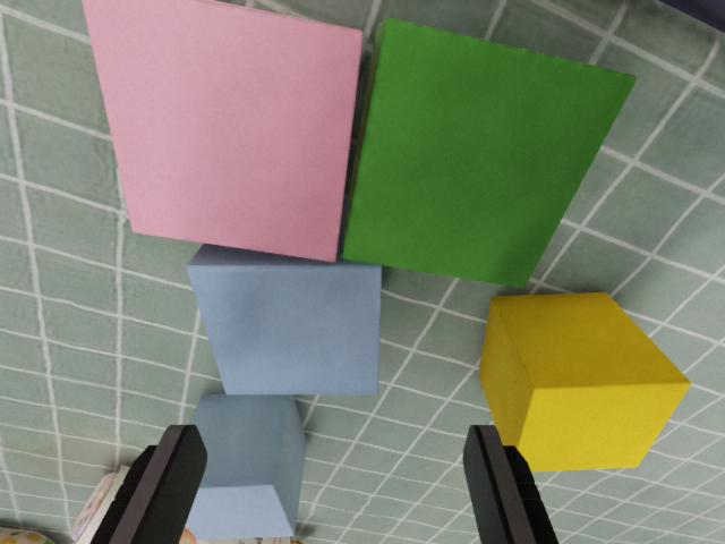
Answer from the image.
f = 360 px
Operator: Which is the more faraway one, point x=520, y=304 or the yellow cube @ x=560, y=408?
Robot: point x=520, y=304
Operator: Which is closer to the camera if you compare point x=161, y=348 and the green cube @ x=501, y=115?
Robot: the green cube @ x=501, y=115
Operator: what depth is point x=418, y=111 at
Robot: about 10.2 centimetres
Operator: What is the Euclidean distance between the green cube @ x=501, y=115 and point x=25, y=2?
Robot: about 18.9 centimetres
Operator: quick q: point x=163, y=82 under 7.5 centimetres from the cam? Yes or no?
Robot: no
